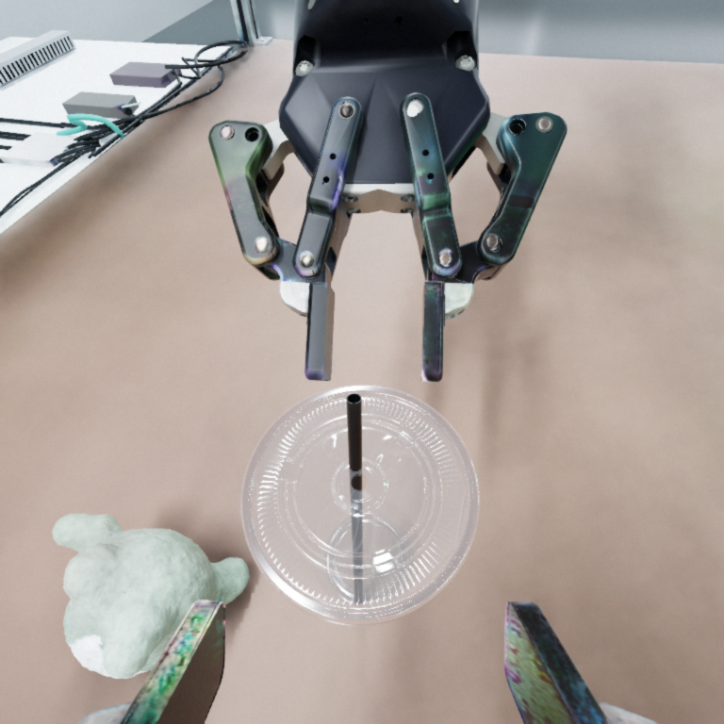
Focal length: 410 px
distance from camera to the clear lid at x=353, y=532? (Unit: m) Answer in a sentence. The range from the camera to the clear lid at x=353, y=532 is 0.161 metres.
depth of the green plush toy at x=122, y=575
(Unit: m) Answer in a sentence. The z-distance from the camera to the green plush toy at x=122, y=575 is 0.211 metres.
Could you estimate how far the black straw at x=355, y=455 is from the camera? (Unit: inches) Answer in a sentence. The depth of the black straw at x=355, y=455 is 6.7 inches.
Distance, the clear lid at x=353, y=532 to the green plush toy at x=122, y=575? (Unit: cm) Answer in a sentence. The real-world distance between the clear lid at x=353, y=532 and the green plush toy at x=122, y=575 is approximately 13.7 centimetres.
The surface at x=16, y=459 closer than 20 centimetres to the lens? Nope
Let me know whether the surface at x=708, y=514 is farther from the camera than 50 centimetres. Nope
